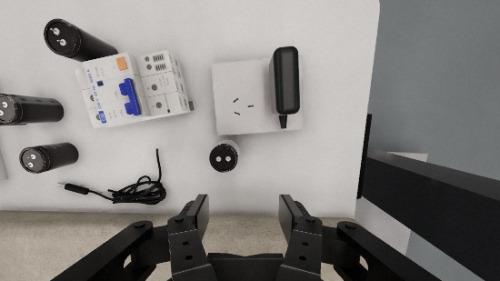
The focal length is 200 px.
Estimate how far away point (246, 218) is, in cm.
26.0
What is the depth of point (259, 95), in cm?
22.4
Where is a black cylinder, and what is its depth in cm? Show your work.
Pixel: (219, 162)
Opposite edges: (215, 146), (235, 166)
Size in pixels = √((235 - 215)² + (166 - 146)²) = 28 px
Actual size ≈ 2.9 cm
Depth = focal length · actual size / size in pixels = 200 · 2.9 / 28 = 20.7 cm
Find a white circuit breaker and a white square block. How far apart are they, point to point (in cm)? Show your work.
White circuit breaker: pixel (120, 89), depth ≈ 19.3 cm
White square block: pixel (260, 95), depth ≈ 22.4 cm
Gap across the image ≈ 13.5 cm
Depth gap = 22.4 - 19.3 = 3.1 cm
Straight-line distance = √(gap across the image² + depth gap²) = √(13.5² + 3.1²) = 13.9 cm
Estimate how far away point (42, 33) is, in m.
0.240
